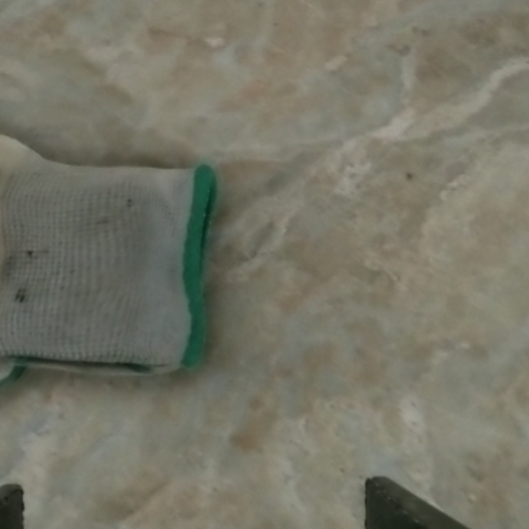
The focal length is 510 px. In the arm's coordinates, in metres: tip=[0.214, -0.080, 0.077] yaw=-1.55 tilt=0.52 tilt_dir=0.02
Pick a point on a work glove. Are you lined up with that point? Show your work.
Work glove: pixel (66, 265)
Where the gripper would land: (209, 479)
Offset right in the image ≈ -0.047 m
Offset up in the image ≈ 0.061 m
Image right, in the arm's axes = (cos(yaw), sin(yaw)) = (cos(-1.55), sin(-1.55)) = (0.021, -1.000)
Image up, in the arm's axes = (-sin(yaw), cos(yaw)) = (1.000, 0.021)
Move = offset right * image right + offset up * image up = -0.047 * (0.021, -1.000) + 0.061 * (1.000, 0.021) = (0.060, 0.048) m
Target = tip + move = (0.214, -0.080) + (0.060, 0.048) = (0.274, -0.032) m
Length of the move = sqrt(0.060^2 + 0.048^2) = 0.077 m
Lined up (within 0.02 m)? 0.077 >= 0.02, so no
